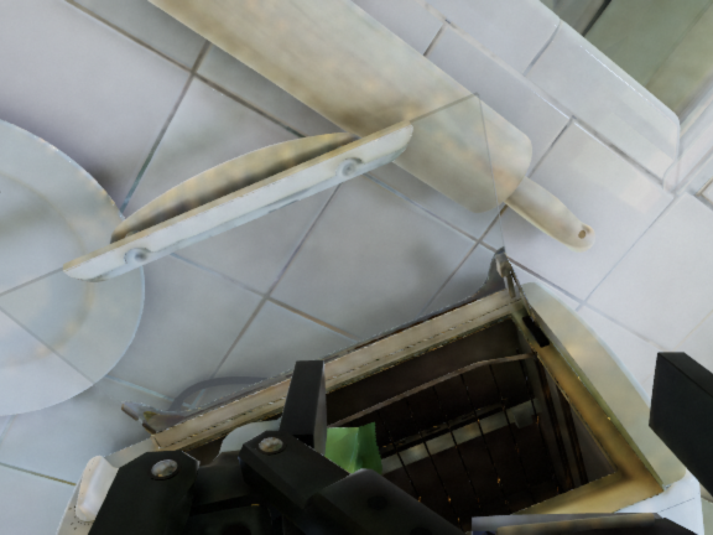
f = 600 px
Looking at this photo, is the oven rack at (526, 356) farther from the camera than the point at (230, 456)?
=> yes
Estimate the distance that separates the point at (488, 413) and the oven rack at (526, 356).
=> 10.0 centimeters
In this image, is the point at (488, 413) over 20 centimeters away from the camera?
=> yes
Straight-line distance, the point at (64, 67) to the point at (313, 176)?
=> 15.8 centimeters
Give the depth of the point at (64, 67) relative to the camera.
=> 33.4 centimeters
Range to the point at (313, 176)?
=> 30.6 centimeters
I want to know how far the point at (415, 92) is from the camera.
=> 31.9 centimeters
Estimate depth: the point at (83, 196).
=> 34.8 centimeters
